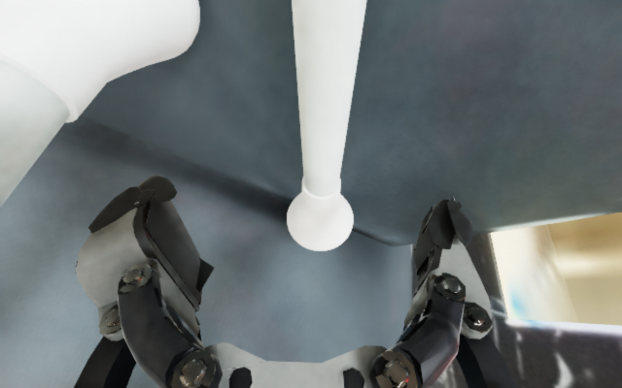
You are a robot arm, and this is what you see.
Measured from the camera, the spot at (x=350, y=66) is 4.0 in away.
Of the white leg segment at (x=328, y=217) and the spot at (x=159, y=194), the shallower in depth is the spot at (x=159, y=194).
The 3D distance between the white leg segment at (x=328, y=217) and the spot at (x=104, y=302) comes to 6.1 in.
